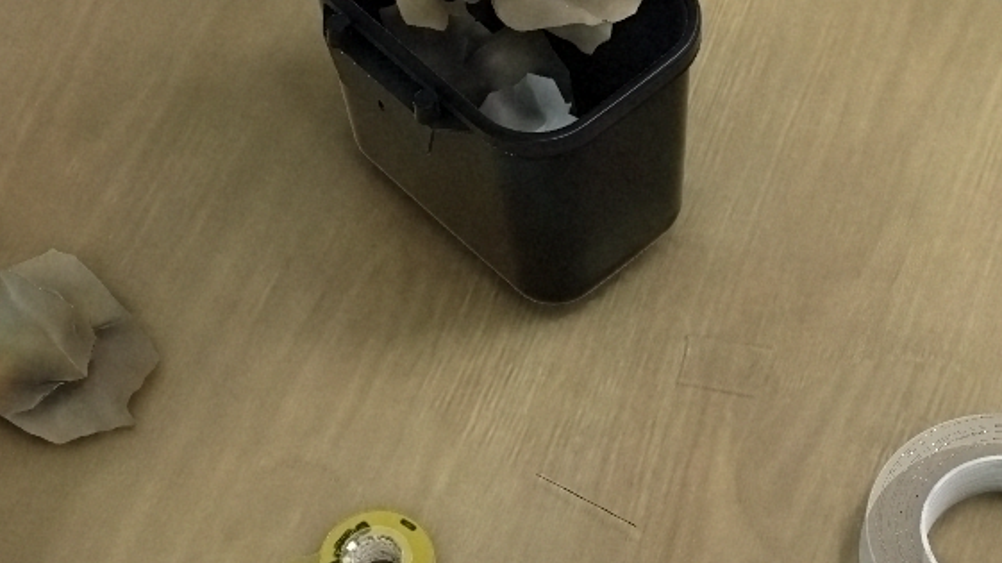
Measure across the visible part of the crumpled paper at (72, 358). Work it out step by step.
Physical span ≈ 9.1 cm
Edges: (66, 441), (80, 262)
Apparent span = √((80 - 66)² + (441 - 262)²) = 180 px
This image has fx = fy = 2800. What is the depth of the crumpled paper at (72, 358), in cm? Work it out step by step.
Distance = focal length × physical span / apparent span = 2800 × 9.1 / 180 = 141.6 cm
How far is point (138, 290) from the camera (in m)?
1.43
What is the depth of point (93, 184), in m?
1.47
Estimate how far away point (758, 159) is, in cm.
147.4
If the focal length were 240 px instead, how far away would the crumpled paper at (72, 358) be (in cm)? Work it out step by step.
Distance = focal length × physical span / apparent span = 240 × 9.1 / 180 = 12.1 cm
